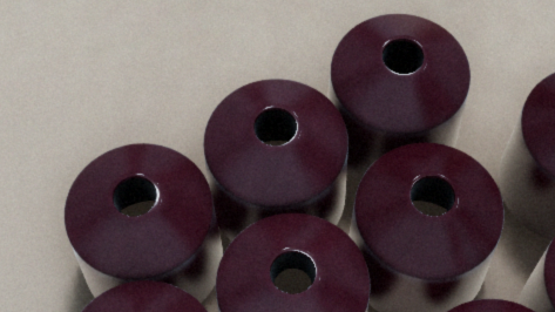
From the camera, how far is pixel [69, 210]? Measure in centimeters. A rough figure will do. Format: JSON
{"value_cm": 22}
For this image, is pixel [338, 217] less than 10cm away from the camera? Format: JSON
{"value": false}
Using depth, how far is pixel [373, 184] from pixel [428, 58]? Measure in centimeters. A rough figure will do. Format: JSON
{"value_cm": 3}
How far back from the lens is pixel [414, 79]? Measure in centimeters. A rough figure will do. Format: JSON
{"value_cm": 22}
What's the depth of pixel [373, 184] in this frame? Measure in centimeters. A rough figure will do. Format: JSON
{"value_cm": 21}
